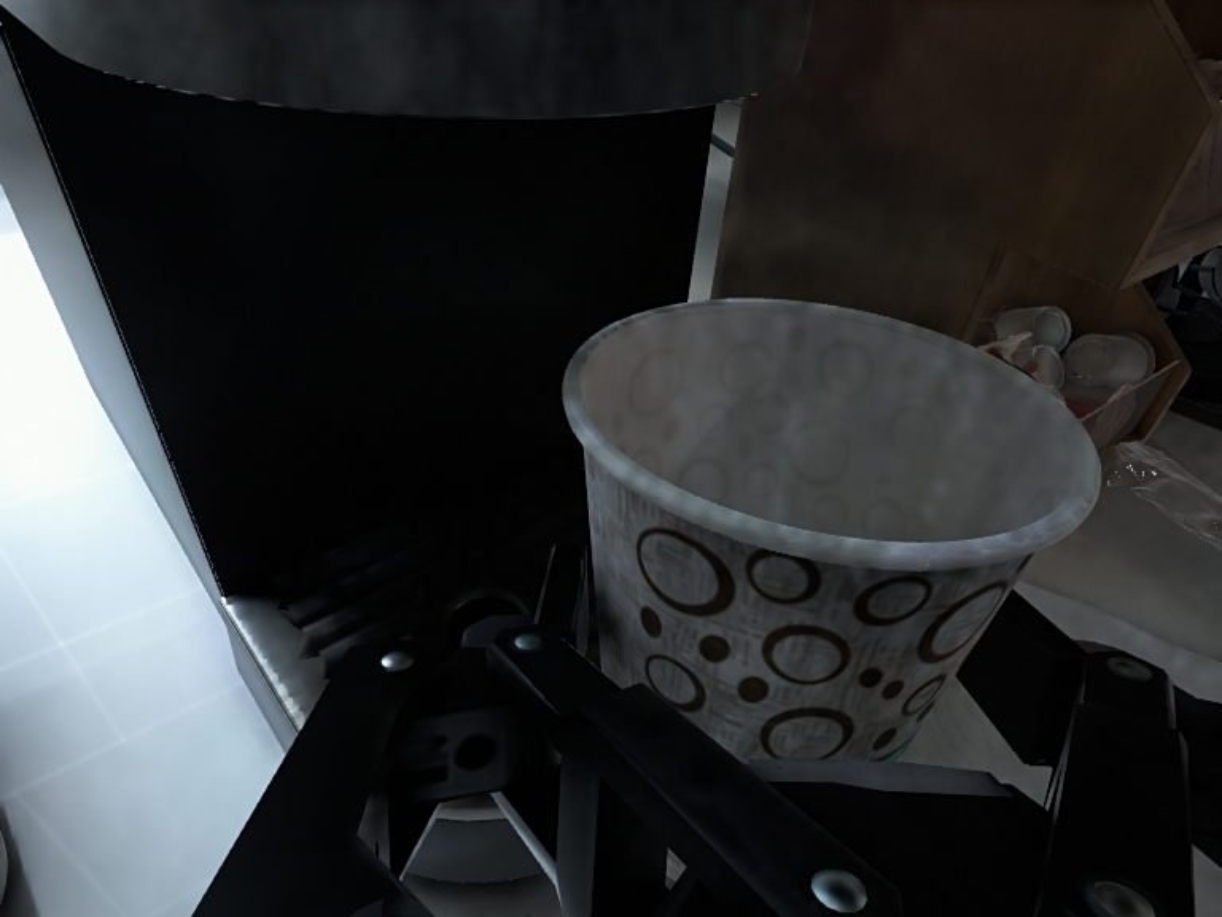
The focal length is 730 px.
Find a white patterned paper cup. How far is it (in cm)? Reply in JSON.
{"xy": [743, 465], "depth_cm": 18.1}
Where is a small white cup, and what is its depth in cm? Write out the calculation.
Location: (1119, 354)
Edge pixels: (1109, 336), (1109, 384)
Apparent size = 384 - 336 = 48 px
Real size ~ 2.4 cm
Depth = focal length * real size / apparent size = 730 * 2.4 / 48 = 36.5 cm
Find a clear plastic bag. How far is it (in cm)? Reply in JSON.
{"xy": [1117, 470], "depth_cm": 34.3}
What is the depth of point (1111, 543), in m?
0.34
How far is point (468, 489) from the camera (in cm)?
27.8
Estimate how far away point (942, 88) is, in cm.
25.7
